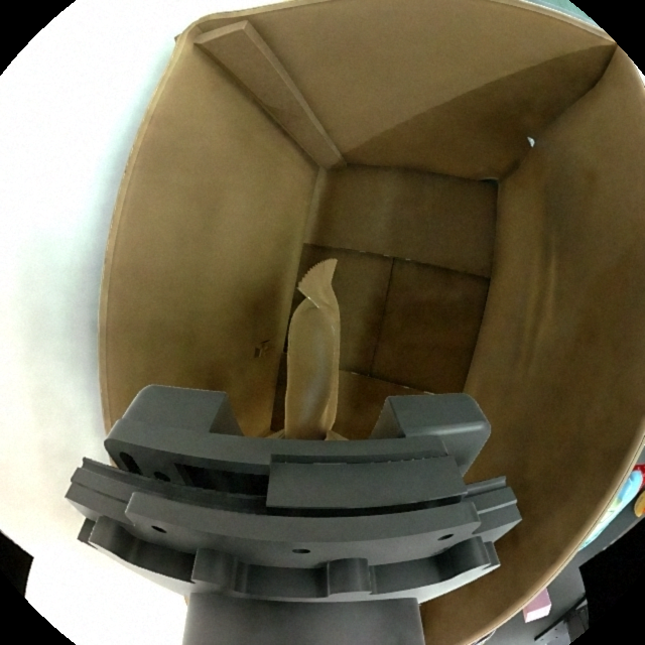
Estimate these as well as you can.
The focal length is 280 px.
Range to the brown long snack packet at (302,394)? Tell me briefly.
About 12.0 cm from the camera.
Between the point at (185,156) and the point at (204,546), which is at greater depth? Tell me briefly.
The point at (185,156) is further.
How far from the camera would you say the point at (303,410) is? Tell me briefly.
Depth: 12.0 cm.
